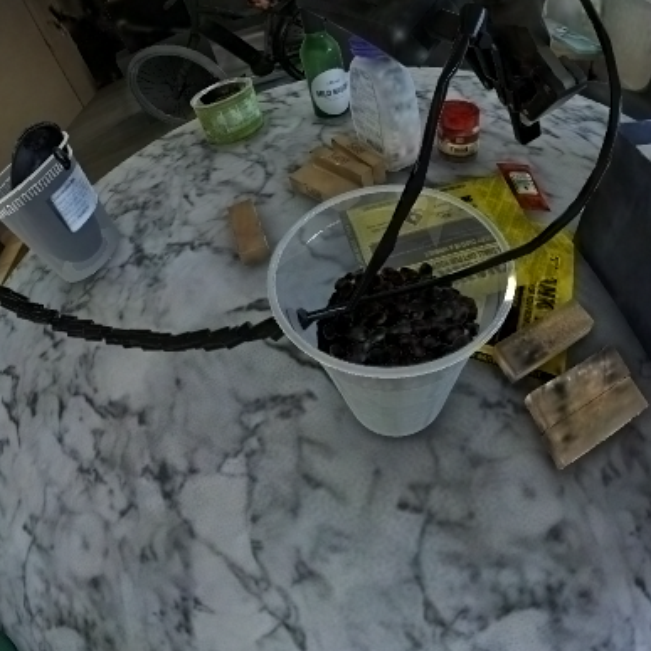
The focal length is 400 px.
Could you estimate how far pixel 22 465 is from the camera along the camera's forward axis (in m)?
0.268

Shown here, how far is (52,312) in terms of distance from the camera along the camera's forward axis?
0.591 feet

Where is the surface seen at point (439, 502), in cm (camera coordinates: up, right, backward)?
(-10.0, 6.7, -20.8)

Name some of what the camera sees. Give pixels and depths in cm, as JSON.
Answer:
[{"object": "tall container", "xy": [52, 201], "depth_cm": 30.5}, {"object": "wooden block", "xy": [544, 345], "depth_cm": 23.0}]

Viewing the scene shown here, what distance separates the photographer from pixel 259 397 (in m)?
0.267

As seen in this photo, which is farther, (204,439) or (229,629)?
(204,439)

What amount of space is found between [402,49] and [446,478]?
0.216 m

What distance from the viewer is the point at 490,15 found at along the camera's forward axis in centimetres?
16.0

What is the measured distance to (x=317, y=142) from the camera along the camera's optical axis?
0.438 meters

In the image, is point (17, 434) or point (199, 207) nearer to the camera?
point (17, 434)

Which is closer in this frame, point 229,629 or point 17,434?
point 229,629

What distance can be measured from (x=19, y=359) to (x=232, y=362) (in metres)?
0.268

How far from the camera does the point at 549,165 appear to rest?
0.352 m

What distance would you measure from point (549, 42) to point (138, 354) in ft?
1.216

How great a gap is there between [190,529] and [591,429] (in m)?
0.255

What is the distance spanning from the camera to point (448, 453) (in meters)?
0.223

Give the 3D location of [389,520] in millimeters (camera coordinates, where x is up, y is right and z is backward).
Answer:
(-111, 37, -207)

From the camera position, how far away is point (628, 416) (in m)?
0.194
